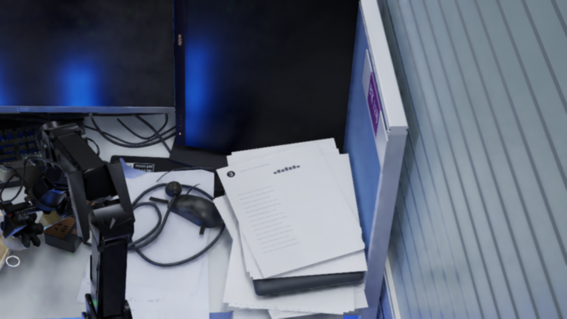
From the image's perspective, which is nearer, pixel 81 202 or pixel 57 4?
pixel 81 202

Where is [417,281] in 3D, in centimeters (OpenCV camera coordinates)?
(22.8, 20.8, 199.6)

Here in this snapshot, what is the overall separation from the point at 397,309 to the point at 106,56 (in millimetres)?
755

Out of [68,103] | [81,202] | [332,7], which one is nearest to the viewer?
[81,202]

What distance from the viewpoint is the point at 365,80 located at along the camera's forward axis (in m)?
2.14

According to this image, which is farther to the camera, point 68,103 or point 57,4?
point 68,103

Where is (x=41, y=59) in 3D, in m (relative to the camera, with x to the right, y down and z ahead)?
(-0.478, -0.197, 2.315)

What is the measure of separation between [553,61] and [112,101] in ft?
4.23

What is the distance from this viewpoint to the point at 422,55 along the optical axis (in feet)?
6.29

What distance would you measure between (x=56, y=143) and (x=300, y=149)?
1.874 ft

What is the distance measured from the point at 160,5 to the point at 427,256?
28.90 inches

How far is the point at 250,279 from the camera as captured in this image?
2183 mm

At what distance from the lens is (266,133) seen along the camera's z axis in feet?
8.01

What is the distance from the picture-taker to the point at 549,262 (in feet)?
4.27

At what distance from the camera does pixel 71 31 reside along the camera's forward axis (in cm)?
227.5

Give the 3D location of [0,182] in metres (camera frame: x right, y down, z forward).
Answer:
(-0.578, 0.047, 2.398)

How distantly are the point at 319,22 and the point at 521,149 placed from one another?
90.7cm

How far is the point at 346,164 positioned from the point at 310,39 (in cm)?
26.0

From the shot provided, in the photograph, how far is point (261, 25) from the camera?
2268mm

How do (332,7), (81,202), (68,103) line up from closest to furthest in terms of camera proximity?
(81,202) → (332,7) → (68,103)

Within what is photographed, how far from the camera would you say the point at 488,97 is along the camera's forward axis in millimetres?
1531

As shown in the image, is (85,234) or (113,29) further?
(113,29)

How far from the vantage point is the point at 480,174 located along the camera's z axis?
62.05 inches
